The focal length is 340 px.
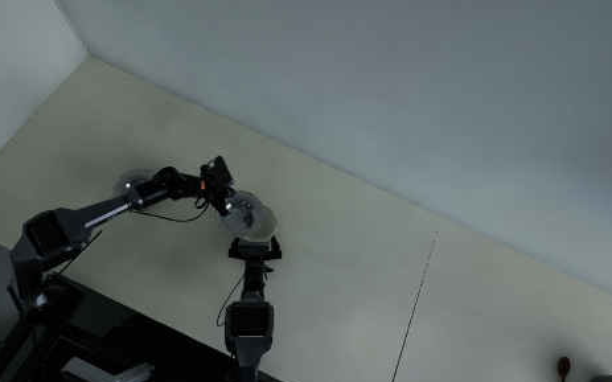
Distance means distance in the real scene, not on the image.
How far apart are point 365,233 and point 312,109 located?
1.544 feet

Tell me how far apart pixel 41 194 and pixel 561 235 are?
1.62m

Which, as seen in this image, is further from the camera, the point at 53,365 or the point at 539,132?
the point at 53,365

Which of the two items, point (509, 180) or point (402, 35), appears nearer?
point (402, 35)

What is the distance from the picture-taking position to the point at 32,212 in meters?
1.05

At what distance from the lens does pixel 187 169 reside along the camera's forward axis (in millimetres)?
1176

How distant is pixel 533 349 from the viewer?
115.2cm

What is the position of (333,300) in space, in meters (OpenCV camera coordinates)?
(0.089, 0.351, 1.104)

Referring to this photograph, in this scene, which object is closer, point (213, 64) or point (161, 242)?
point (213, 64)

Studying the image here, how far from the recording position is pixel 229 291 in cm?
106.4

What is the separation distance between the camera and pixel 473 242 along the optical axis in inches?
49.27

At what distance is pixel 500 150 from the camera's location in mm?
849

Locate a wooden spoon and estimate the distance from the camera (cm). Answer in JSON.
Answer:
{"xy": [562, 370], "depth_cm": 113.9}

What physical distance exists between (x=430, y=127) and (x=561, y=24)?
0.35 metres

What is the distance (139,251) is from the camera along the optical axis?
3.484ft

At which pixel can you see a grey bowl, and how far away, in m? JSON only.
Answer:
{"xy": [241, 205], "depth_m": 1.069}

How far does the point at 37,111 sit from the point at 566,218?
1700 millimetres

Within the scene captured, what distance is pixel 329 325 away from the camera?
1076 millimetres

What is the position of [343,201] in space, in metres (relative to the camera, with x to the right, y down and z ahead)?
(0.131, 0.037, 1.226)
